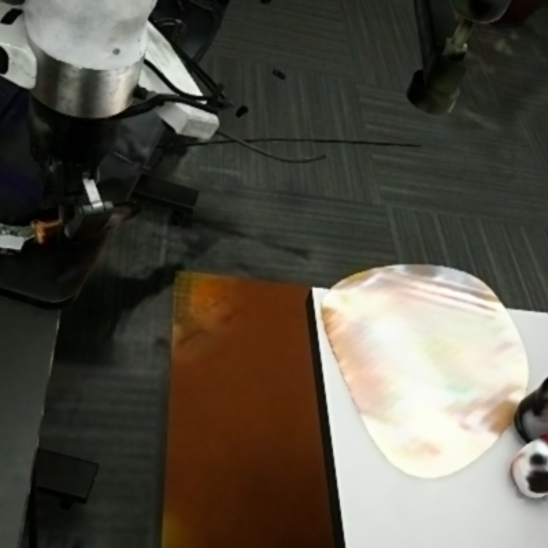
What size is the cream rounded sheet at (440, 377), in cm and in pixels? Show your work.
Physical span ≈ 26.5 cm
Endpoints: (385, 267), (479, 454)
Apparent span = √((479 − 385)² + (454 − 267)²) = 209 px
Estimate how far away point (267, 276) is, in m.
1.758
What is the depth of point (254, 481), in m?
1.384
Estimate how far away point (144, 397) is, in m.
1.455
